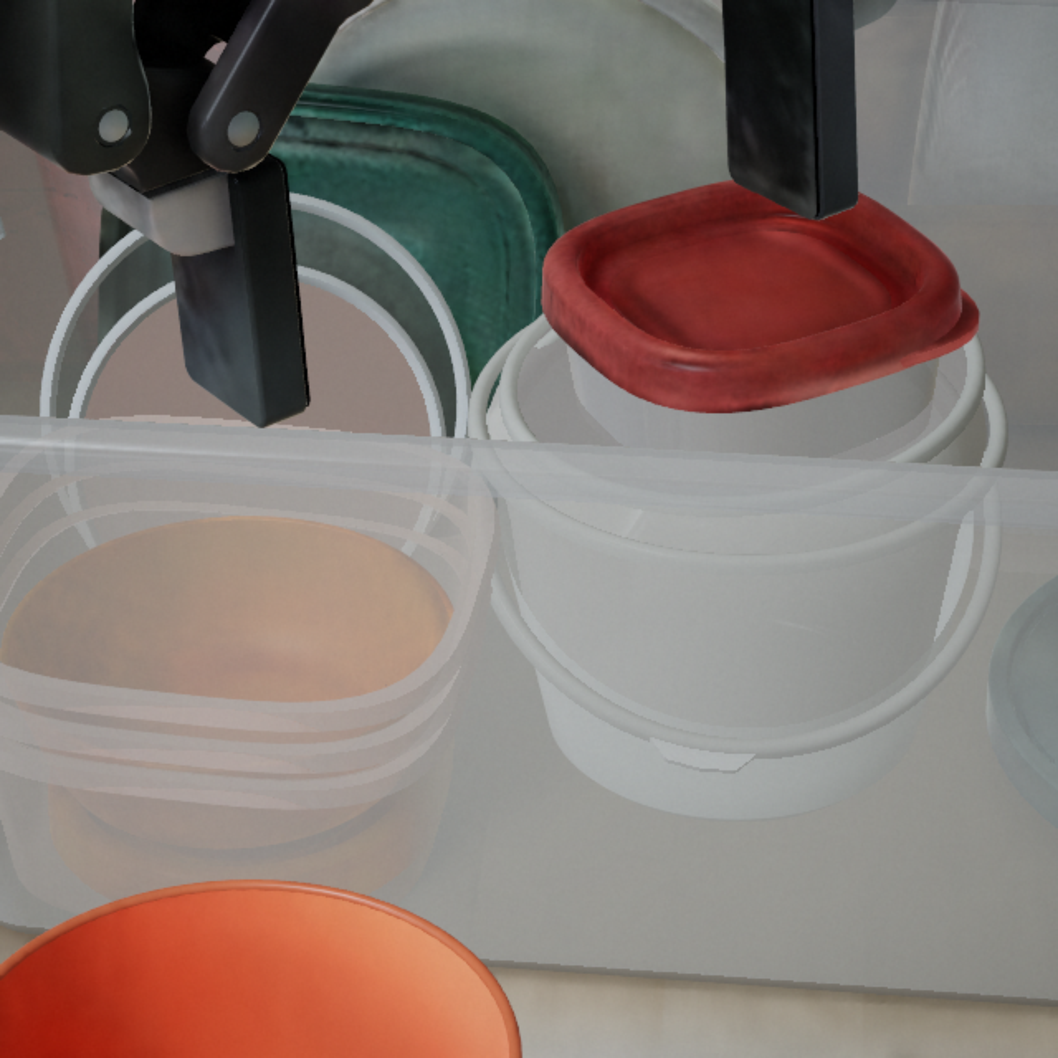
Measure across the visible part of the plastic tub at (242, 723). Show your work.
True span ≈ 3.6 cm
Edge pixels: (84, 706), (304, 725)
Span in pixels = √((304 - 84)² + (725 - 706)²) = 221 px
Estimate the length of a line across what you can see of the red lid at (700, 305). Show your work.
True span ≈ 6.8 cm
Edge pixels: (563, 340), (938, 246)
Span in pixels = √((938 - 563)² + (340 - 246)²) = 387 px
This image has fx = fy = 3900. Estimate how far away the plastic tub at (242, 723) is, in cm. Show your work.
Distance from the camera = focal length × true span / span in pixels = 3900 × 3.6 / 221 = 63.5 cm
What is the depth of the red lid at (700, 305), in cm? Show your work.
Distance from the camera = focal length × true span / span in pixels = 3900 × 6.8 / 387 = 68.5 cm
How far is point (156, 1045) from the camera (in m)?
0.537
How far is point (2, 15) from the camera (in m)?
0.478
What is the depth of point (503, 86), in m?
0.742
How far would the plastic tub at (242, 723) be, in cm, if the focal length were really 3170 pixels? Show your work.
Distance from the camera = focal length × true span / span in pixels = 3170 × 3.6 / 221 = 51.6 cm
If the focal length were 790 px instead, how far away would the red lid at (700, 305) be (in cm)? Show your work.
Distance from the camera = focal length × true span / span in pixels = 790 × 6.8 / 387 = 13.9 cm
